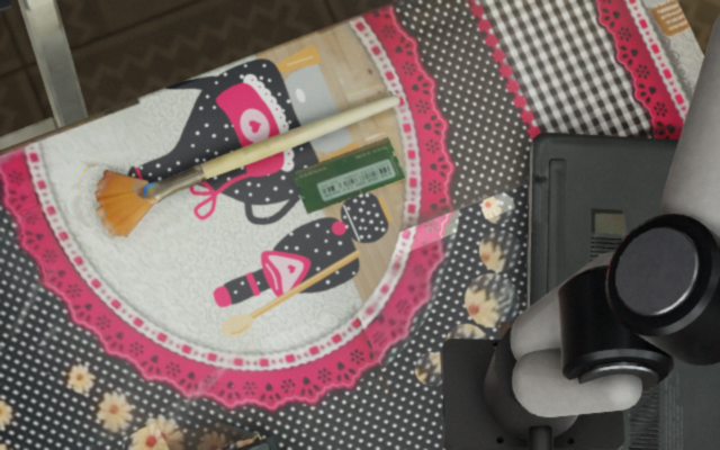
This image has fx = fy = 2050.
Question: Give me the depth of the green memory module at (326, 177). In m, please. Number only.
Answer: 1.4

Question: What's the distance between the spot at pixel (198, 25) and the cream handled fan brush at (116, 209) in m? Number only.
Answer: 0.8

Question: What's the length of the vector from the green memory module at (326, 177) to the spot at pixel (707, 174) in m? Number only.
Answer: 0.4

